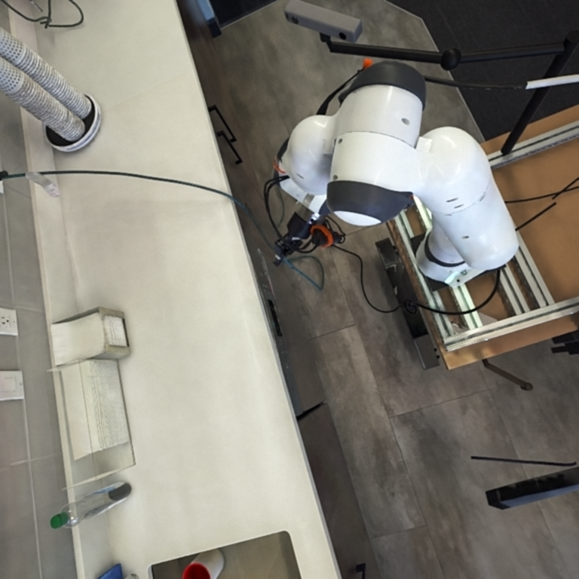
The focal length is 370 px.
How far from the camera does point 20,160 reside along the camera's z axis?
4.027ft

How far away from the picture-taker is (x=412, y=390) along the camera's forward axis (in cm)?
173.4

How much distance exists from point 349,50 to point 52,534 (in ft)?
4.385

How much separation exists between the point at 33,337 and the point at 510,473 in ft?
6.072

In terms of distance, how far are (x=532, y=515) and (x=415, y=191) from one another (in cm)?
168.3

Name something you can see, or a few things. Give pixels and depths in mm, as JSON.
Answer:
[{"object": "grey napkin holder", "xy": [120, 352], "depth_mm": 1086}, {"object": "dishwasher door", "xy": [295, 363], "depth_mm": 1299}, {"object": "clear napkin holder", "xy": [96, 405], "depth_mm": 997}]

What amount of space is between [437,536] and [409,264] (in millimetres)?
1252

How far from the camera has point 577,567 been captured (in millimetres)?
1469

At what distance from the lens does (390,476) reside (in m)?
1.680

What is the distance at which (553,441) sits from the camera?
1.571 m

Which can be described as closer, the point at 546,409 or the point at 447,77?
the point at 546,409

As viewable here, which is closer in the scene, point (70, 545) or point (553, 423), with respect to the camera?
point (70, 545)

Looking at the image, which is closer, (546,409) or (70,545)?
(70,545)

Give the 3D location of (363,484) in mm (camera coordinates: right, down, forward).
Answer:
(334, 887, 1699)

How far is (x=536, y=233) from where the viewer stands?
1.061 meters

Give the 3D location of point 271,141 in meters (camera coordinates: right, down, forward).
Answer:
(-0.103, -0.863, 2.176)

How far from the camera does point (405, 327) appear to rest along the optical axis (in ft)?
5.896

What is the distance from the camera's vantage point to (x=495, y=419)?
5.364 ft
